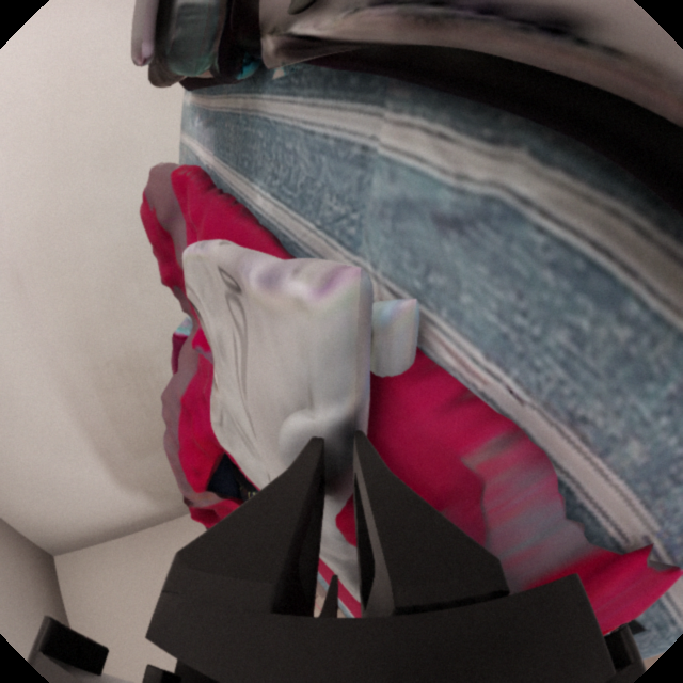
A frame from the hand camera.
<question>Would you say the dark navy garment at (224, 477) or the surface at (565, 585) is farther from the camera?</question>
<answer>The dark navy garment at (224, 477).</answer>
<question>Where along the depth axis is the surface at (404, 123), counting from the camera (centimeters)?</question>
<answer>10.6 cm.</answer>
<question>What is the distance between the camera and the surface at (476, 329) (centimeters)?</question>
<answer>11.2 cm.</answer>
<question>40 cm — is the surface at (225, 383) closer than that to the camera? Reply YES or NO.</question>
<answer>YES.</answer>
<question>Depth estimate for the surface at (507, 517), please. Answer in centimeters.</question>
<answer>8.4 cm.</answer>
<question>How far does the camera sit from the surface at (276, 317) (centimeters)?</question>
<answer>11.2 cm.</answer>
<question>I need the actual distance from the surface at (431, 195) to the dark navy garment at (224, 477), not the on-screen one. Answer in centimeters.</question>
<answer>56.8 cm.</answer>
